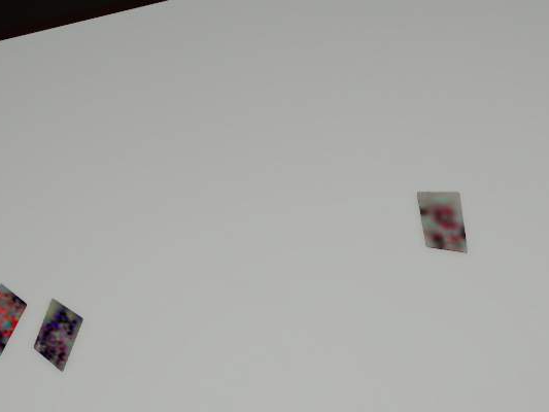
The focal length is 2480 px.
Measured point to point, the small flat rectangular card seen at (x=432, y=208) and the spot at (x=49, y=325) are 45 cm apart.
The spot at (x=60, y=361) lies at a distance from the spot at (x=425, y=215) of about 45 cm.
The small flat rectangular card seen at (x=432, y=208) appears at a camera distance of 260 cm.
In this image, the depth of the spot at (x=138, y=6) is roughly 269 cm.
The spot at (x=49, y=325) sits 238 cm from the camera.
The straight-line distance between the spot at (x=138, y=6) and the spot at (x=65, y=316) is 45 cm.
The real-world distance between the spot at (x=455, y=237) and the spot at (x=49, y=321) is approximately 46 cm.
From the lens, the spot at (x=60, y=361) is about 235 cm away.
